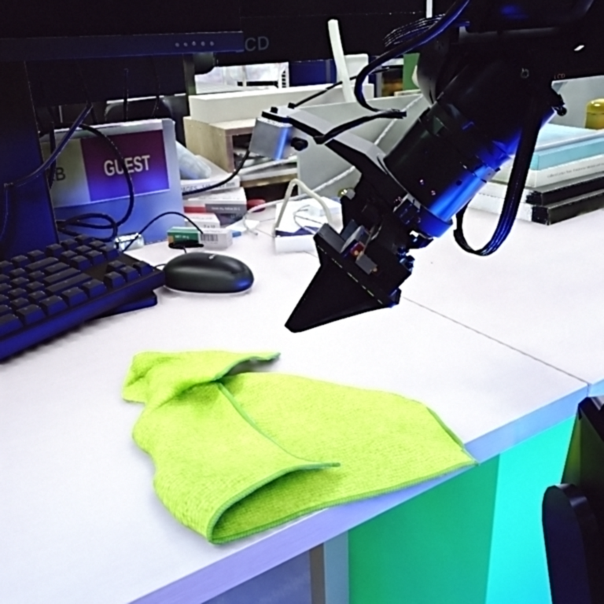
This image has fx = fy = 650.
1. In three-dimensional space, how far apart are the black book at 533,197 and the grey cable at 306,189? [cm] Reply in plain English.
Around 35.8 cm.
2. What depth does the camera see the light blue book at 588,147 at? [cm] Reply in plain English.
It's roughly 97.8 cm from the lens.
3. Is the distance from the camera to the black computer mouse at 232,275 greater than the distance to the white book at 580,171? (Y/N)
N
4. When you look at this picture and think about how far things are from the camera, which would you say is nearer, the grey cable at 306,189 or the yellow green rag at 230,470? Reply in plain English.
Pretty sure it's the yellow green rag.
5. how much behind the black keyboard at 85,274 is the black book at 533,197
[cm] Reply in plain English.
Around 24.2 cm deeper.
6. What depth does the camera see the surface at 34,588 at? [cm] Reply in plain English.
Around 34.2 cm.
